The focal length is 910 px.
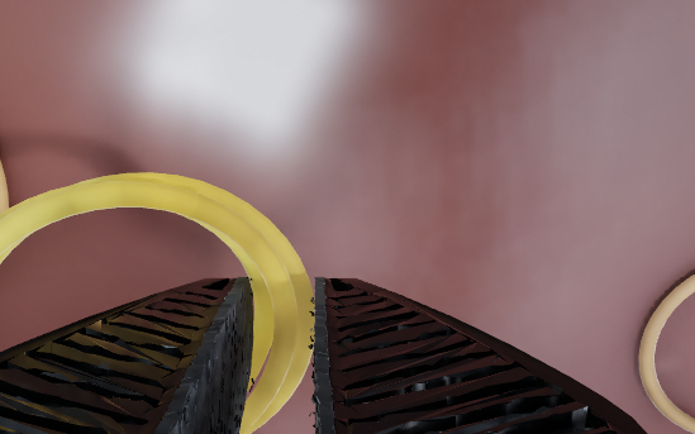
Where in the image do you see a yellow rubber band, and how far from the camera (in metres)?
(27, 222), 0.099 metres

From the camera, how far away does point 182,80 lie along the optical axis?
0.529 ft

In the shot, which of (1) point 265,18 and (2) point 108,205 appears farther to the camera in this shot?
(1) point 265,18

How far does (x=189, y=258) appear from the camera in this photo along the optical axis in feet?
0.572

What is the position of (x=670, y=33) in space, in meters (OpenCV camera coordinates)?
(0.056, -0.032, 0.157)

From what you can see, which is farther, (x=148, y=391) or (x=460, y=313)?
(x=460, y=313)

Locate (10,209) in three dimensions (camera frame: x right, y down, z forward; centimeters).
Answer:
(-3.8, -0.1, 10.2)

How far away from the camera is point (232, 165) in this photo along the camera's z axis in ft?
0.548

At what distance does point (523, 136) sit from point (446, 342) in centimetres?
8.2

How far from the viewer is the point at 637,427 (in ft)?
0.242

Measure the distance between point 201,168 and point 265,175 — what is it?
0.012m

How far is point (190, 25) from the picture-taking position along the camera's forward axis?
0.158 m

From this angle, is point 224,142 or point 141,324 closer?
point 141,324

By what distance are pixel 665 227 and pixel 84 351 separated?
0.390 feet

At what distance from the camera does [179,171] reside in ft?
0.550

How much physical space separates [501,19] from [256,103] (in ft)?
0.149

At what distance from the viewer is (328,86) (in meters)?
0.161

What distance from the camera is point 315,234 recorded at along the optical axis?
0.172 meters
